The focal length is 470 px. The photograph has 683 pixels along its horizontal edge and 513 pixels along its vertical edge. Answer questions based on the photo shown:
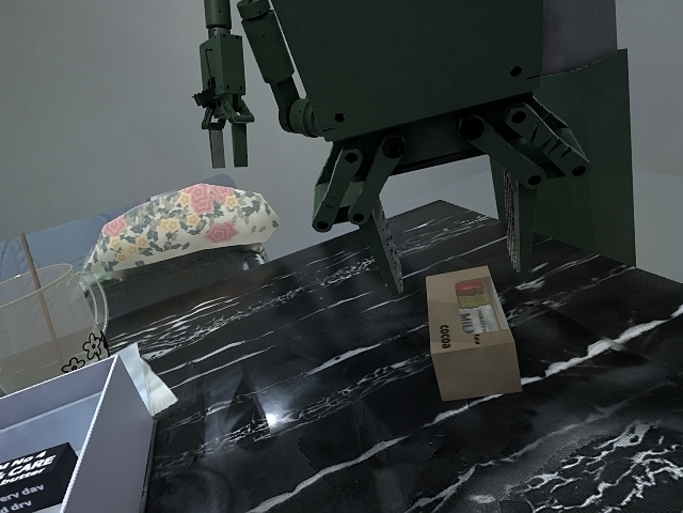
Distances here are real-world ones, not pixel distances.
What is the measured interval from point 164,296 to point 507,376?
58.5 centimetres

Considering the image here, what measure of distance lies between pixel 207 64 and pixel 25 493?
0.687 metres

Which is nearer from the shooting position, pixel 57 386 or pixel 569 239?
pixel 57 386

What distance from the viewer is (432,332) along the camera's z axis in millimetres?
285

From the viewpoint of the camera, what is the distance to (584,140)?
585mm

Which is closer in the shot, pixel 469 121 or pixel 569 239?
pixel 469 121

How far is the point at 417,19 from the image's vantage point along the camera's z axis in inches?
6.64

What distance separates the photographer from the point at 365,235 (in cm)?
26.2

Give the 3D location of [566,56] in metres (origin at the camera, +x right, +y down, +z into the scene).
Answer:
(0.268, -0.239, 0.560)

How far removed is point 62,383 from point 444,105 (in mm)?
296

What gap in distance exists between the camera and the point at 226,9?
781 mm

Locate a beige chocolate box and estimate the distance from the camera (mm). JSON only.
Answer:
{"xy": [476, 322], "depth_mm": 283}

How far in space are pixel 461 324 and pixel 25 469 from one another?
10.82 inches

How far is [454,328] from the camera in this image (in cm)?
28.3

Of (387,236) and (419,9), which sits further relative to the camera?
(387,236)

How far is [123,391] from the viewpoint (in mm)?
303

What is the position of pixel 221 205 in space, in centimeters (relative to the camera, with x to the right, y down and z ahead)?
(-17.5, -7.4, 68.2)

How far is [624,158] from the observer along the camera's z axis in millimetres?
653
